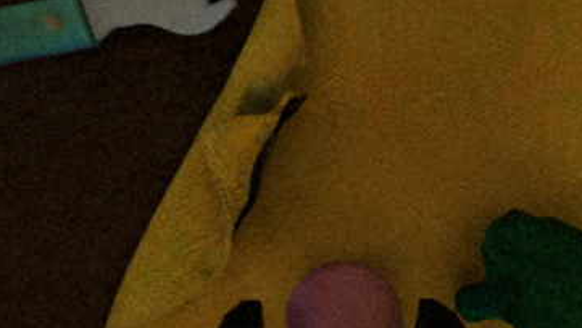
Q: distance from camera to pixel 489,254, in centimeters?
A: About 11.5 cm
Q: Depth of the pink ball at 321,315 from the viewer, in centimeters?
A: About 12.4 cm
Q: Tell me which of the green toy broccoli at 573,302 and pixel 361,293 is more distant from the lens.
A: Pixel 361,293
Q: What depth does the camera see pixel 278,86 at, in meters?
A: About 0.126 m
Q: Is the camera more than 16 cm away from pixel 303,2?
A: No
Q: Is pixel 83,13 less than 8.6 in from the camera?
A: Yes
